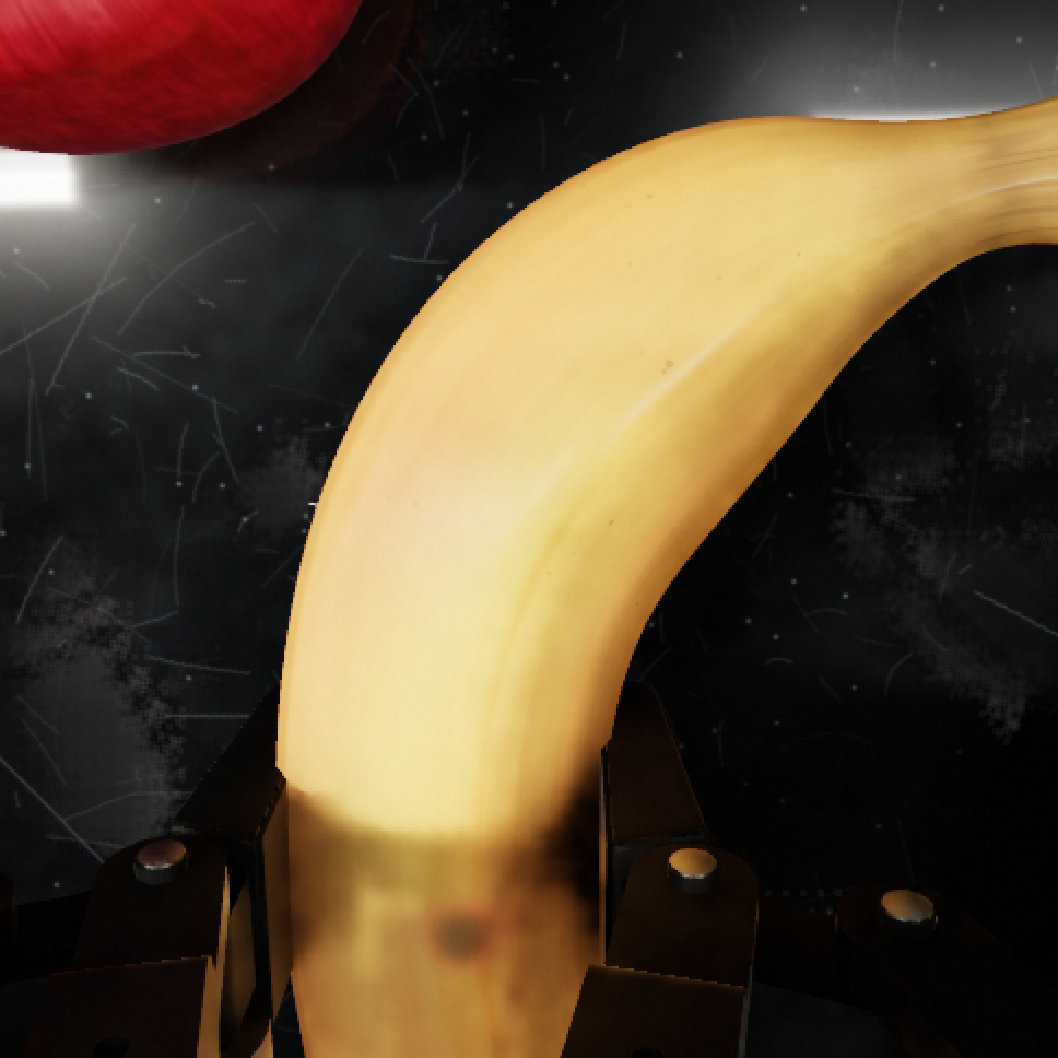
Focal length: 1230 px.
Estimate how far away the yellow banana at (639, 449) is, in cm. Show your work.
Physical size ≈ 11.4 cm
Endpoints: (292, 992), (850, 120)
Size in the image = sqrt((850 - 292)^2 + (992 - 120)^2) = 1035 px
Depth = focal length * physical size / size in the image = 1230 * 11.4 / 1035 = 13.5 cm
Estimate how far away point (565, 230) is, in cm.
12.7
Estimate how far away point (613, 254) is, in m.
0.13
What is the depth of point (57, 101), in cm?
12.5
